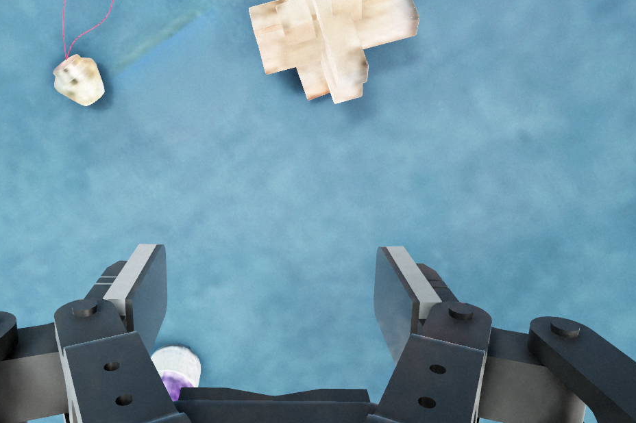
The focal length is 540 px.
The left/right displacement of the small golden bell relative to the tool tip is nine centimetres left.
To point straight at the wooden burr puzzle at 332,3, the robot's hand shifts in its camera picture up.
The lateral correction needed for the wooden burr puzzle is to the right.
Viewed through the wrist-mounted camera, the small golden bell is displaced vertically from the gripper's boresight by five centimetres up.
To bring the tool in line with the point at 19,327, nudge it left.
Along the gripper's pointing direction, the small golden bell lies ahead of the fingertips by thirteen centimetres.
